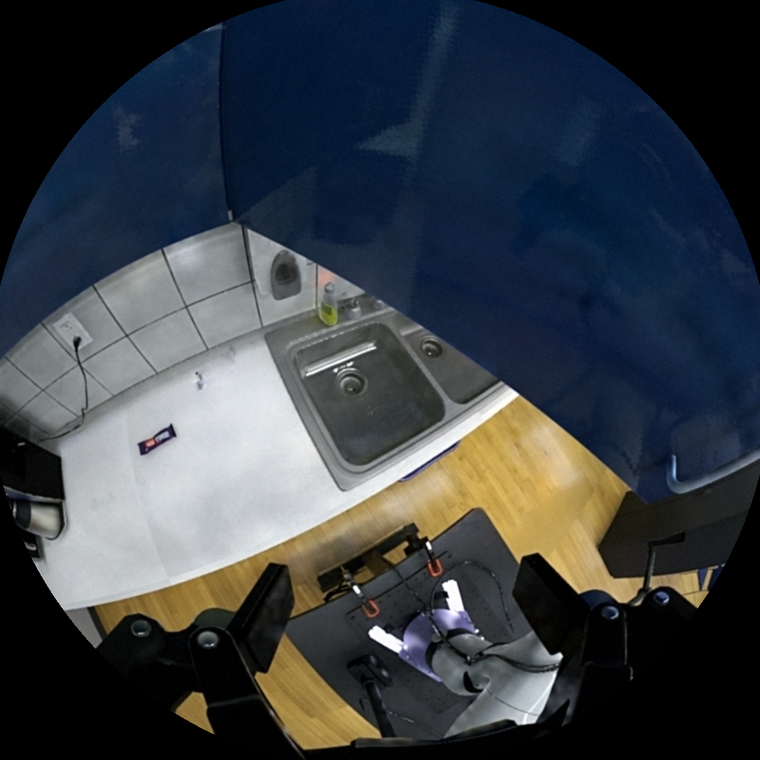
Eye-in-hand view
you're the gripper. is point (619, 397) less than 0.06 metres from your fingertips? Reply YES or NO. NO
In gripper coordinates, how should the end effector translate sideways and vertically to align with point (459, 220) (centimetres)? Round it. Right by 3 centimetres and up by 15 centimetres
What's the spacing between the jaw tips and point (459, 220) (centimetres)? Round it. Around 15 centimetres
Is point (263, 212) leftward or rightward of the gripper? Left
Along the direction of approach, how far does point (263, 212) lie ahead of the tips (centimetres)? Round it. Around 8 centimetres
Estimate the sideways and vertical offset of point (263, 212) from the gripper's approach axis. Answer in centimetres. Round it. Left by 10 centimetres and up by 21 centimetres
